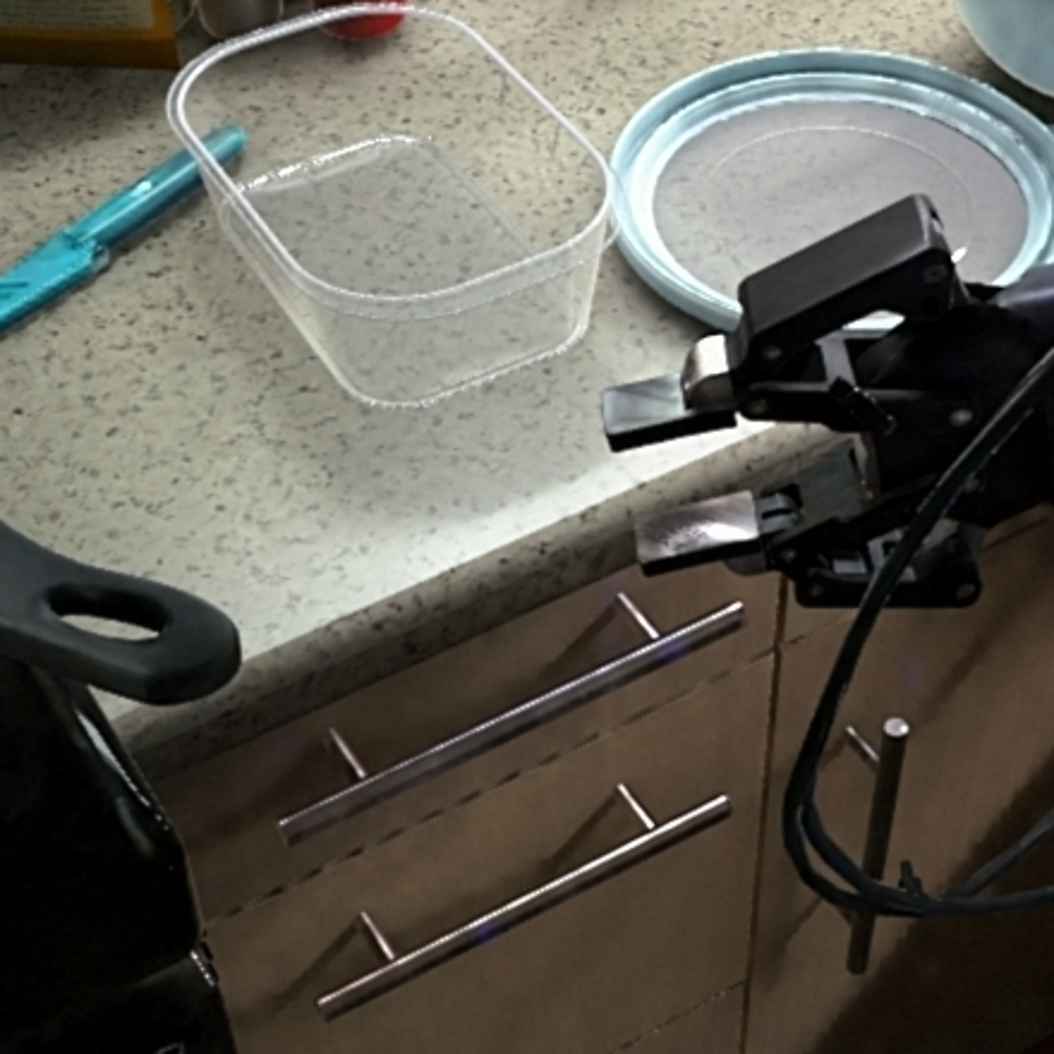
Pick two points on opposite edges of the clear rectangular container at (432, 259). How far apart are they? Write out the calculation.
Physical size ≈ 13.4 cm
Edges: (268, 289), (533, 90)
Apparent size = √((533 - 268)² + (289 - 90)²) = 331 px
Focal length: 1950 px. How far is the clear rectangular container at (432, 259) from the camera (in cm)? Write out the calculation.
Depth = focal length × physical size / apparent size = 1950 × 13.4 / 331 = 78.9 cm
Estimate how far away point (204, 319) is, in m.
0.774
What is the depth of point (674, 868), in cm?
96.0
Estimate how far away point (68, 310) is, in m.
0.781
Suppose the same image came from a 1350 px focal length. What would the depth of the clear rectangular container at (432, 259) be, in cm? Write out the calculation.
Depth = focal length × physical size / apparent size = 1350 × 13.4 / 331 = 54.7 cm
